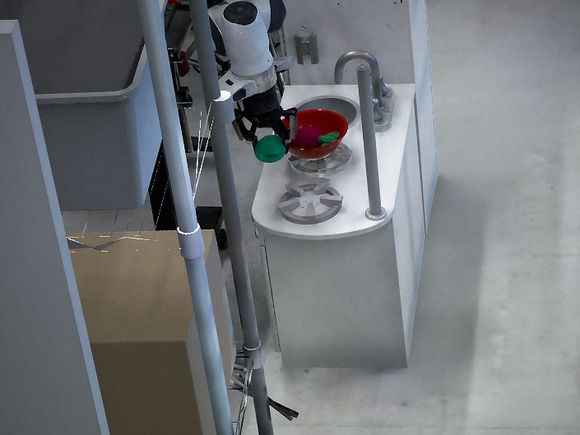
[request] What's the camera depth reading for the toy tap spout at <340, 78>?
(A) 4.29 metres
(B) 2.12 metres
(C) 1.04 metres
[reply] (A) 4.29 metres
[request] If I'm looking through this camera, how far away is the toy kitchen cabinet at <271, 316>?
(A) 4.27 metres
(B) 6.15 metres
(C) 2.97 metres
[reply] (A) 4.27 metres
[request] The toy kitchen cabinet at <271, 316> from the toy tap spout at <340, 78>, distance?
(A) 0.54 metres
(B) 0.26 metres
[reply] (A) 0.54 metres
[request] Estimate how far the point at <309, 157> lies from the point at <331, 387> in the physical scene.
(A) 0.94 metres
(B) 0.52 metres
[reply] (B) 0.52 metres
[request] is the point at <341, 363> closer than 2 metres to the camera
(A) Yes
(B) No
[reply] (B) No
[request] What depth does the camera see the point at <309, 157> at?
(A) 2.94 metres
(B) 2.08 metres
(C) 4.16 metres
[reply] (C) 4.16 metres
